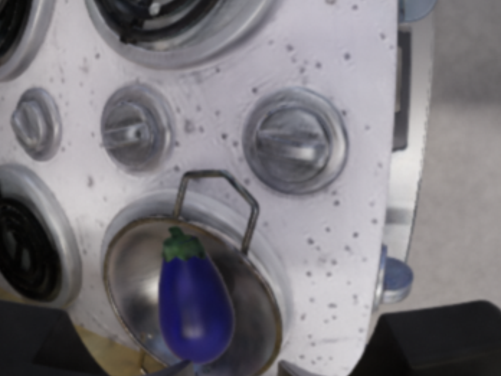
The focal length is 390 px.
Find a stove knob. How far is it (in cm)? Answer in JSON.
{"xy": [294, 149], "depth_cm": 16.8}
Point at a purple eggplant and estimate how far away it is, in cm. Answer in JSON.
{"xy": [186, 280], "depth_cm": 16.4}
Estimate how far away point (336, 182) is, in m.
0.19
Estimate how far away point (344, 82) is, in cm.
17.5
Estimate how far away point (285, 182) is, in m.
0.18
